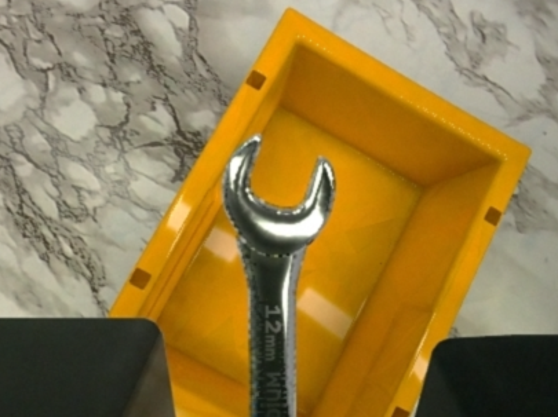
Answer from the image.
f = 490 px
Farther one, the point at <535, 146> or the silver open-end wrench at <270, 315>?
point at <535, 146>
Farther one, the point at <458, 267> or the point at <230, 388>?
point at <230, 388>
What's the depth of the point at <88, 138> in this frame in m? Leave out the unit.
0.265
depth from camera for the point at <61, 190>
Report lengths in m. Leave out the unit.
0.260
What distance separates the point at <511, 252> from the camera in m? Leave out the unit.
0.286
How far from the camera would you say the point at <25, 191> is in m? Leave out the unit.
0.258
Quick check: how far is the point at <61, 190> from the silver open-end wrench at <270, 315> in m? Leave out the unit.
0.191
